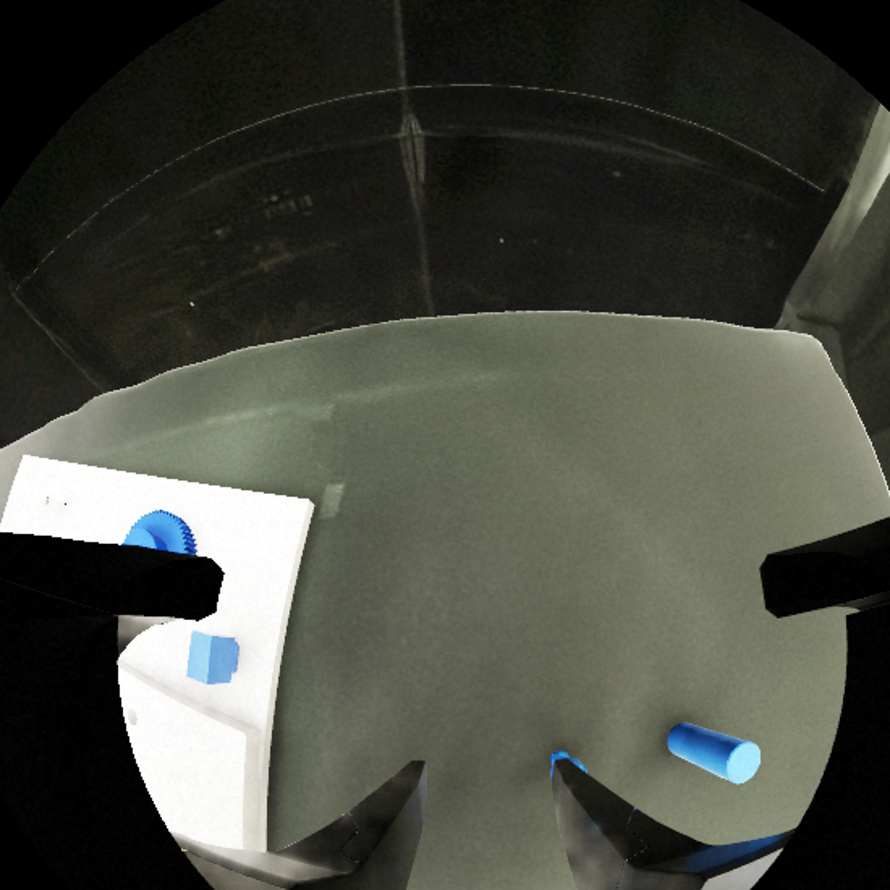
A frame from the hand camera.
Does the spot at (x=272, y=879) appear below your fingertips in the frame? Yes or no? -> yes
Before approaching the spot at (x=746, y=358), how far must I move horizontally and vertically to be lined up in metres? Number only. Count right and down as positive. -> 0.184, -0.185
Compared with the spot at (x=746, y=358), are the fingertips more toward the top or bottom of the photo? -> bottom
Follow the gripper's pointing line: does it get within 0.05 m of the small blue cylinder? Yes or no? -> no
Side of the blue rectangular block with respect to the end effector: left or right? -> left
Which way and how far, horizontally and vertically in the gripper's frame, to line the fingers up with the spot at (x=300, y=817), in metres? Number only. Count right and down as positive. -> -0.087, 0.066
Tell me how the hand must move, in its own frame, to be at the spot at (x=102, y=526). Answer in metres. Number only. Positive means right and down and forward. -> -0.249, -0.066, 0.071
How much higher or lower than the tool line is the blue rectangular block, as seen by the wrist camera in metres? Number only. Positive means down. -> -0.016
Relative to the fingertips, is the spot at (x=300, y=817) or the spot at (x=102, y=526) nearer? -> spot at (x=300, y=817)
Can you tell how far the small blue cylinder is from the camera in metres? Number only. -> 0.100
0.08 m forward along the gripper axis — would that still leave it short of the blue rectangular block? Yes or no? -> no
